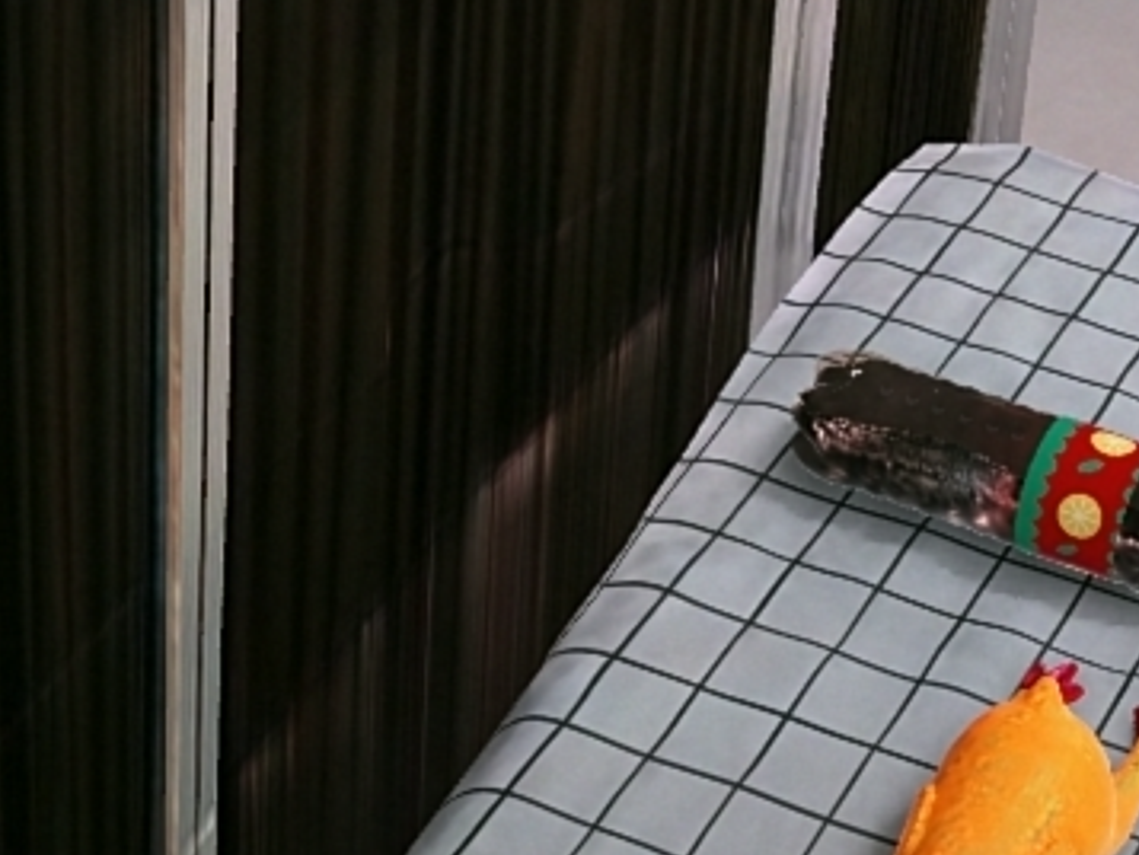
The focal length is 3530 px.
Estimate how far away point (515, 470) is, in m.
1.865
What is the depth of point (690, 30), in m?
1.850
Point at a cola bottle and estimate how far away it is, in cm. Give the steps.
Pixel: (920, 416)
Endpoints: (1010, 545), (1056, 415)
Apparent span = sqrt((1056 - 1010)^2 + (545 - 415)^2) = 138 px
Actual span: about 5.8 cm
Distance from the camera = focal length * actual span / apparent span = 3530 * 5.8 / 138 = 148.4 cm
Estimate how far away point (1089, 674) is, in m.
1.449
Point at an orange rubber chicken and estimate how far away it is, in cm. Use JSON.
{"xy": [984, 802], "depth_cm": 129.0}
